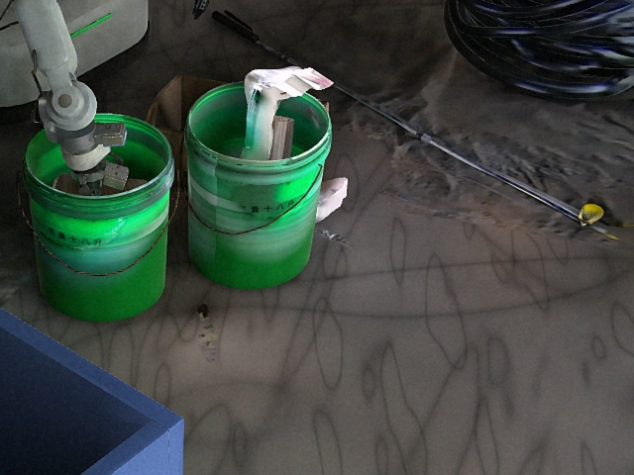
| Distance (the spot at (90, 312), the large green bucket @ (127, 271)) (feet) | 0.4 |
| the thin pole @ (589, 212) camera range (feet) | 15.0 |
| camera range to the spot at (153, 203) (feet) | 13.4 |
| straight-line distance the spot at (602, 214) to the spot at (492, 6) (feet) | 2.2 |
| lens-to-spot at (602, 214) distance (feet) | 14.9 |
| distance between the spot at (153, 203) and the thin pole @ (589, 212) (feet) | 3.4 |
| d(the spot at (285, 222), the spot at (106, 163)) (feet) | 1.3 |
